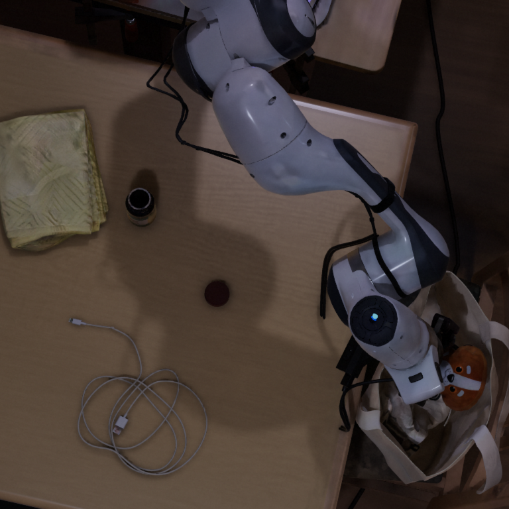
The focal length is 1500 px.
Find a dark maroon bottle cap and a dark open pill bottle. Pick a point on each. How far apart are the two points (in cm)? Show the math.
Dark maroon bottle cap: at (219, 292), depth ≈ 241.7 cm
Dark open pill bottle: at (137, 210), depth ≈ 236.8 cm
Offset across the image ≈ 18.2 cm
Depth offset = 241.7 - 236.8 = 4.9 cm
Total distance = sqrt(offset across the image^2 + depth offset^2) = sqrt(18.2^2 + 4.9^2) = 18.8 cm
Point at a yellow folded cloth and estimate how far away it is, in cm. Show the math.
Location: (38, 183)
Edge pixels: (34, 115), (61, 242)
Span in pixels = sqrt((61 - 34)^2 + (242 - 115)^2) = 130 px
True span ≈ 21.3 cm
Distance from the camera = focal length * true span / span in pixels = 1500 * 21.3 / 130 = 245.8 cm
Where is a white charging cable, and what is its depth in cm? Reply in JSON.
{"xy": [123, 421], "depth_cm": 235.8}
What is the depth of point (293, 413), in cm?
239.0
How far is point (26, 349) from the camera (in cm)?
238.2
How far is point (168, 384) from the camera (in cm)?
238.6
